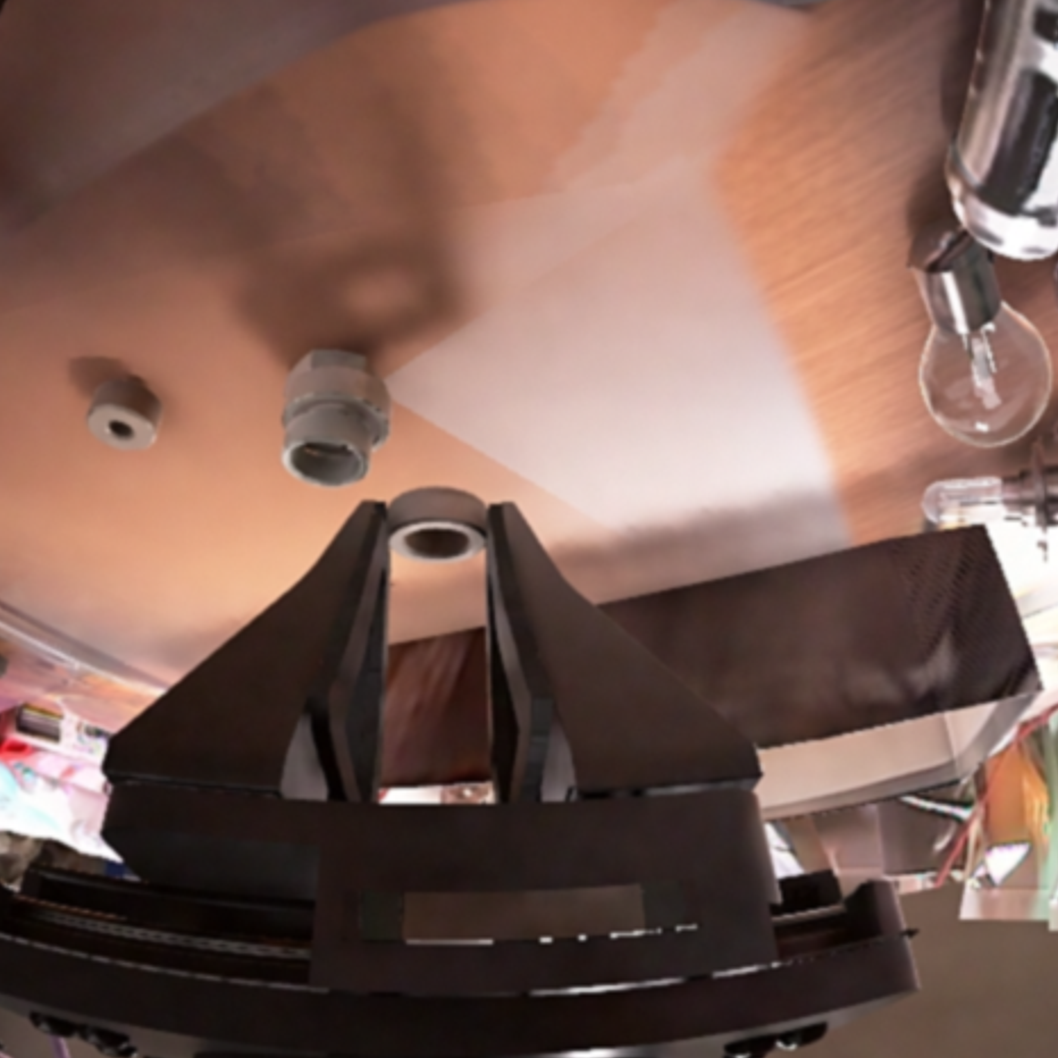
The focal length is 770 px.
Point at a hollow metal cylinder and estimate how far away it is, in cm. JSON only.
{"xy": [371, 409], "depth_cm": 14.5}
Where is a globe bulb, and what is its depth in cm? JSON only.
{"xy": [1002, 355], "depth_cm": 11.5}
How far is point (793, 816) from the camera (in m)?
0.377
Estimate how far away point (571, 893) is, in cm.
6.2
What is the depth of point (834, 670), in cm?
19.8
